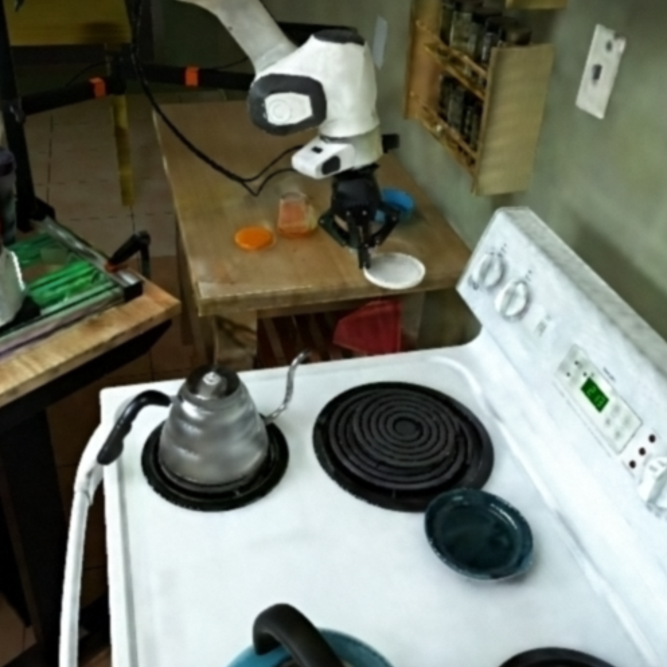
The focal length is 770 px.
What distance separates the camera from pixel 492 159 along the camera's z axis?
122.6 centimetres

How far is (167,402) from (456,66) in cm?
79.9

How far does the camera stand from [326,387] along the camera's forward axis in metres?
1.138

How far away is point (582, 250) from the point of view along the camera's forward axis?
1.150 meters

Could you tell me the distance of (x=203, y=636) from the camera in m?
0.811

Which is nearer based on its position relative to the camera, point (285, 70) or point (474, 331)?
point (285, 70)

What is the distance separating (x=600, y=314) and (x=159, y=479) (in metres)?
0.567

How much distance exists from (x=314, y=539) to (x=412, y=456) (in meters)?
0.178

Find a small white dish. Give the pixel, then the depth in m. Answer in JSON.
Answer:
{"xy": [397, 276], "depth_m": 1.207}

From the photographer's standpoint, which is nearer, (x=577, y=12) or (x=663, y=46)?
(x=663, y=46)

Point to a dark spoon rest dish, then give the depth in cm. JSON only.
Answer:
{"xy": [480, 526], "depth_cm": 94.7}

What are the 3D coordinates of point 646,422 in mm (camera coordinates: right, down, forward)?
(323, 92, 815)

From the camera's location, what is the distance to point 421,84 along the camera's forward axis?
4.874 ft

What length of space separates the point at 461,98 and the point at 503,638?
88.8cm

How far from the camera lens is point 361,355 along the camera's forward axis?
1.728 meters

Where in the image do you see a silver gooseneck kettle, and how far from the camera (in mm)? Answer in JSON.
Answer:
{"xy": [231, 426], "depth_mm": 940}

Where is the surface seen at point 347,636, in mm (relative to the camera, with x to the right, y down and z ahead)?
(12, 273, 706)

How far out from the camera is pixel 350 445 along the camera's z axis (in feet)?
3.398

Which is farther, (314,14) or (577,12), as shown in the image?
(314,14)

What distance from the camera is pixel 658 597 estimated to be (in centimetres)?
86.9
